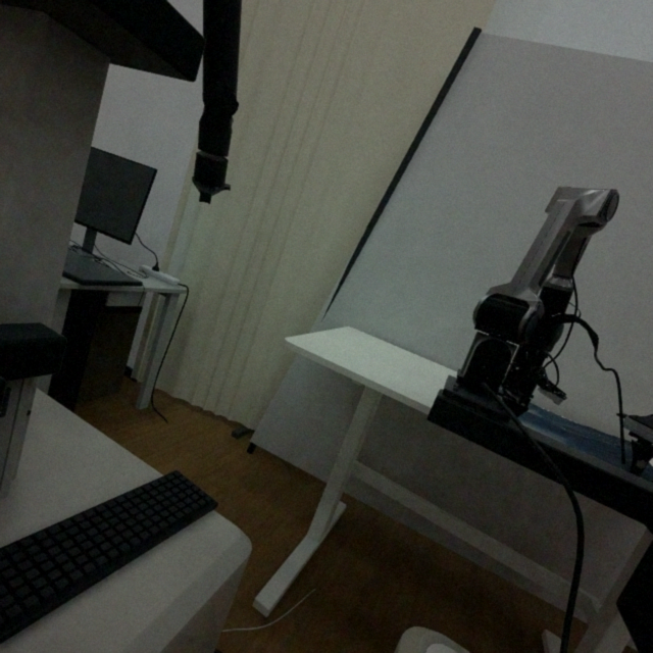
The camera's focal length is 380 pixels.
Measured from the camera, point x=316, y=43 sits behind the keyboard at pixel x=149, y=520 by 935 mm.
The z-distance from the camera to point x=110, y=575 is 583 mm.
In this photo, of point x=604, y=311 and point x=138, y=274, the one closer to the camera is point x=604, y=311.
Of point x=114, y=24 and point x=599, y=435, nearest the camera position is point x=114, y=24.
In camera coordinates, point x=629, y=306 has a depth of 1262 mm.
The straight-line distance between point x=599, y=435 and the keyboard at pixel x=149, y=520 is 1173 mm.
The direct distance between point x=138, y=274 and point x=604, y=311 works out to 1827 mm.
